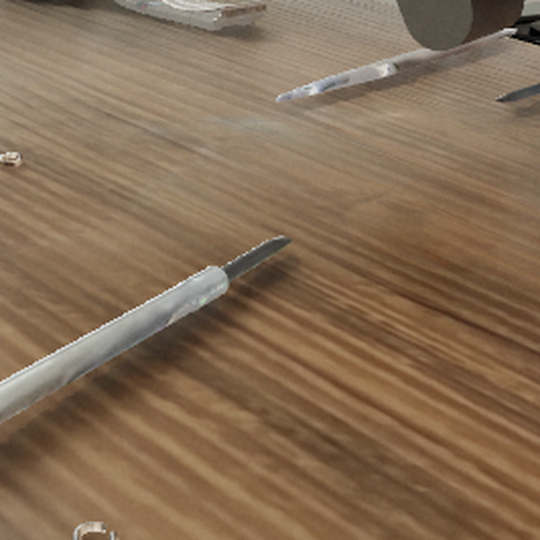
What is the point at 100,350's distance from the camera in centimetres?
23.5

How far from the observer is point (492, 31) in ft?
1.262

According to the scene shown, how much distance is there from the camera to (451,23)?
14.53 inches

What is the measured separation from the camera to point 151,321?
0.812 feet

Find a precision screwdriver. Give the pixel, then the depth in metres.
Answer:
[31,384], 0.220 metres

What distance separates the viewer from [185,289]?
25.9 centimetres
